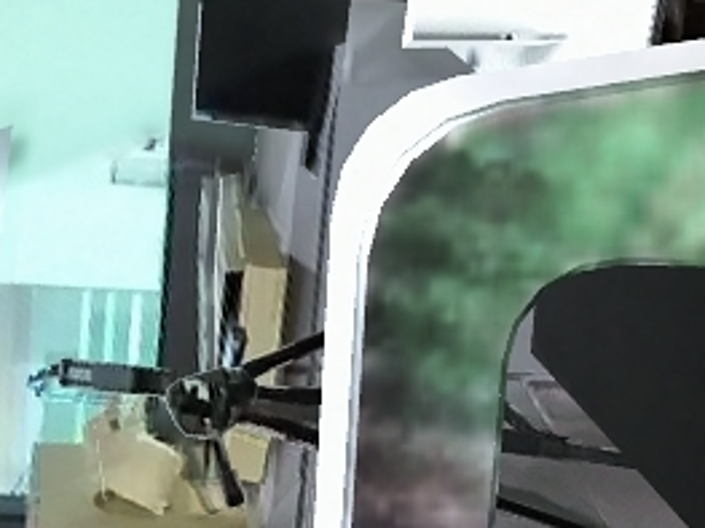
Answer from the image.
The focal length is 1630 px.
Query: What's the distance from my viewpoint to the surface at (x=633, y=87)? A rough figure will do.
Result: 14 cm
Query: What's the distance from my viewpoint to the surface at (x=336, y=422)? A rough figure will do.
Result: 15 cm
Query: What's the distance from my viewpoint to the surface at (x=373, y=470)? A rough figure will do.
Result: 15 cm
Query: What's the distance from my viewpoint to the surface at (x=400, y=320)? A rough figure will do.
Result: 14 cm
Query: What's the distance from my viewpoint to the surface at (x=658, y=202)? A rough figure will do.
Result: 14 cm
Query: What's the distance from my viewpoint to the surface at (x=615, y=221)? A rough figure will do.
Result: 14 cm
